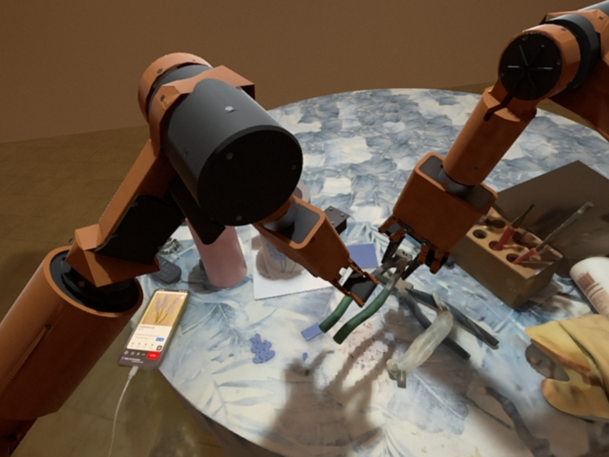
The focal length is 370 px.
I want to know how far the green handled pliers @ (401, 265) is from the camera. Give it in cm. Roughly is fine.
54
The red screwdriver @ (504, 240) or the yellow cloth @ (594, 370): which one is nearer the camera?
yellow cloth
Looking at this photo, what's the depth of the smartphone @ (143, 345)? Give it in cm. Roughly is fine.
63
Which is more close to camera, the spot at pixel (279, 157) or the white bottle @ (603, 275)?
spot at pixel (279, 157)
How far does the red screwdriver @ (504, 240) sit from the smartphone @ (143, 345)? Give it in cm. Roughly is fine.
63
